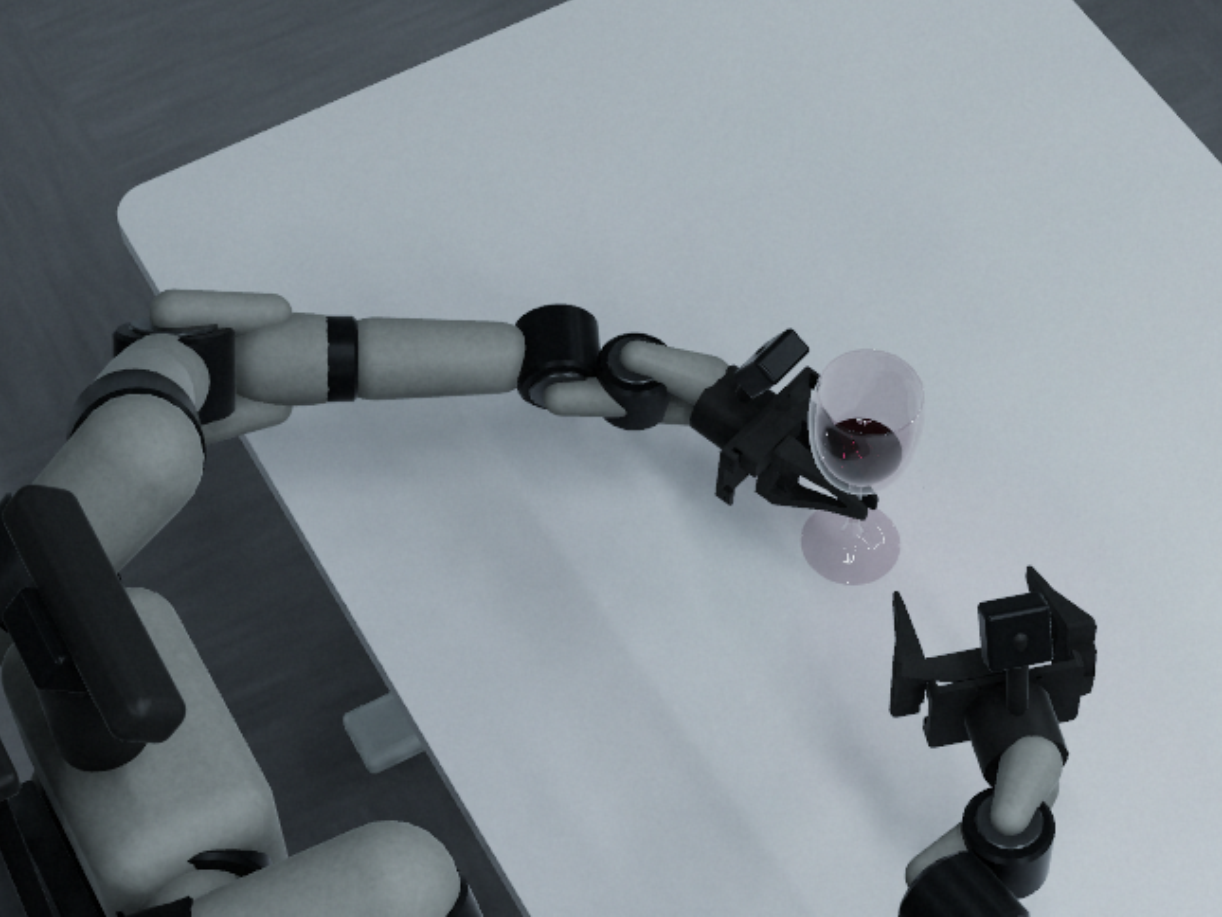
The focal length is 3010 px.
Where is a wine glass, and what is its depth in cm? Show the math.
Position in the image: (864, 413)
Edges: (842, 490), (888, 352)
Apparent size = √((888 − 842)² + (490 − 352)²) = 145 px
True size ≈ 10.2 cm
Distance = focal length × true size / apparent size = 3010 × 10.2 / 145 = 211.7 cm
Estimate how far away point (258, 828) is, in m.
1.786
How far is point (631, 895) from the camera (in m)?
2.121
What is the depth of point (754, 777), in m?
2.171
